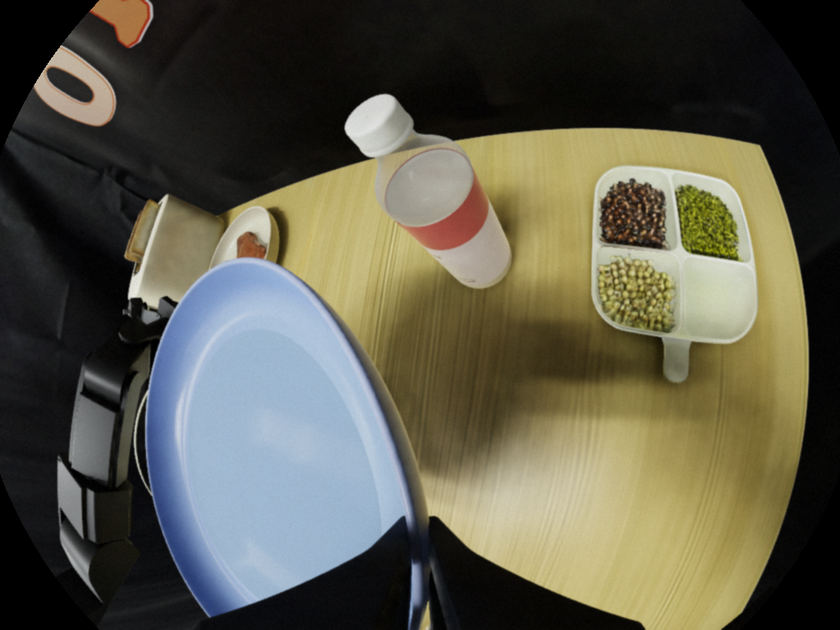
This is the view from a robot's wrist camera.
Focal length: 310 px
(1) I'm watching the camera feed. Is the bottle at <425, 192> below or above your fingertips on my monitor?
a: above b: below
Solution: a
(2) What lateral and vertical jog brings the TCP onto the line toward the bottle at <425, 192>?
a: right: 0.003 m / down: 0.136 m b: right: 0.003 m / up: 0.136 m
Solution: b
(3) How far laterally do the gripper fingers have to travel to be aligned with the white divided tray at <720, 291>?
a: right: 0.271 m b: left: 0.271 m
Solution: a
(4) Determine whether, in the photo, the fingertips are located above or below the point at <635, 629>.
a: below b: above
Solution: b
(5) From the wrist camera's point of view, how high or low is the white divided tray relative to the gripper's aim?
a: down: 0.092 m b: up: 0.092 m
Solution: b
